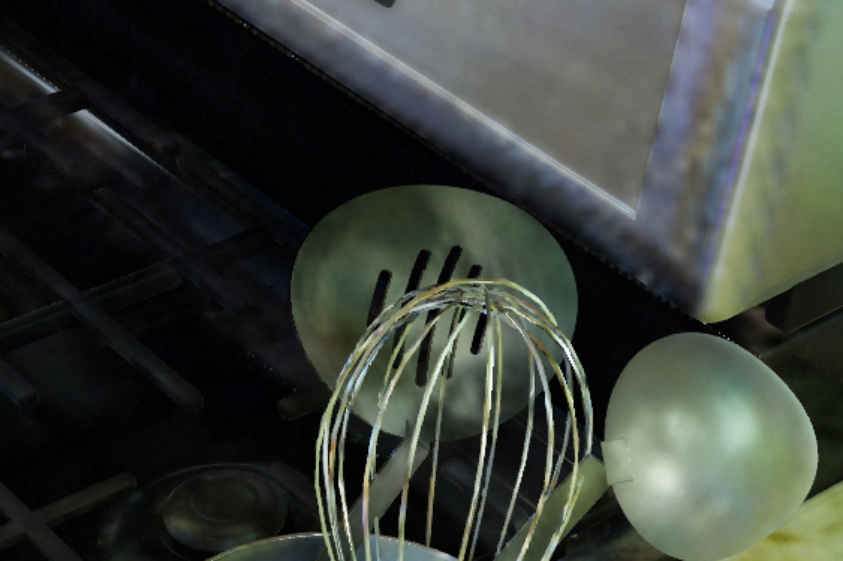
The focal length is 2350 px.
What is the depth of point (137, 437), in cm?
108.9
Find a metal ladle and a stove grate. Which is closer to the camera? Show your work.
Metal ladle: pixel (694, 400), depth ≈ 70.2 cm
Stove grate: pixel (24, 132), depth ≈ 121.8 cm
Depths: 70.2 < 121.8
Closer: metal ladle
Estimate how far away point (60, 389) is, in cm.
111.5
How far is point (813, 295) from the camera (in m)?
0.972
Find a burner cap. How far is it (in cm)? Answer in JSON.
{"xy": [189, 516], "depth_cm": 101.3}
